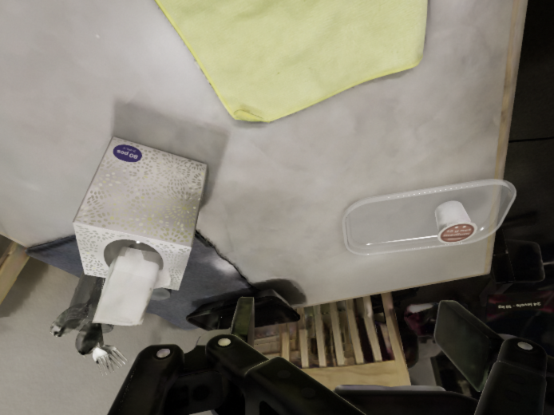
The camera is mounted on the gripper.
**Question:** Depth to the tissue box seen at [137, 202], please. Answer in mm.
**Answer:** roughly 345 millimeters

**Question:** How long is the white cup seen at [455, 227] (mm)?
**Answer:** roughly 60 millimeters

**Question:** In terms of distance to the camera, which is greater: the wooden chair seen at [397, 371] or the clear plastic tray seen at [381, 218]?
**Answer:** the wooden chair

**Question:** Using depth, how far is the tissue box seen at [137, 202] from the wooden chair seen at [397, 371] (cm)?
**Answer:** roughly 92.9 centimeters

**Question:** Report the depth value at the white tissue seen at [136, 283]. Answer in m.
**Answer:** roughly 0.349 meters

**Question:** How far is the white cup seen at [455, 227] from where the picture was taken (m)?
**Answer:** roughly 0.438 meters

